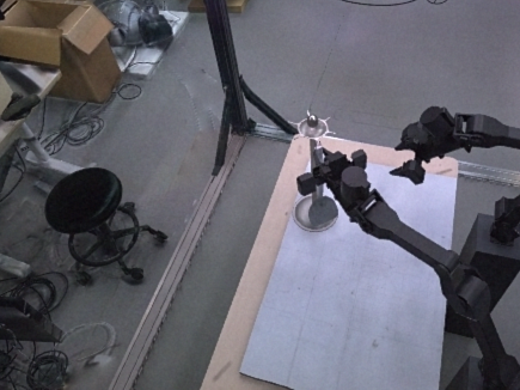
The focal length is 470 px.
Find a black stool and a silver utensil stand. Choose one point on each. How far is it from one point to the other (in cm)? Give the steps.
Black stool: pixel (69, 215), depth ≈ 191.0 cm
Silver utensil stand: pixel (311, 132), depth ≈ 123.7 cm
Difference in the image plane ≈ 95.8 cm
Depth difference = 191.0 - 123.7 = 67.3 cm
Distance = sqrt(difference in the image plane^2 + depth difference^2) = sqrt(95.8^2 + 67.3^2) = 117.1 cm
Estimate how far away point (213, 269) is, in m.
2.19
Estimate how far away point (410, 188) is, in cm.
158.3
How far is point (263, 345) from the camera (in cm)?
130.7
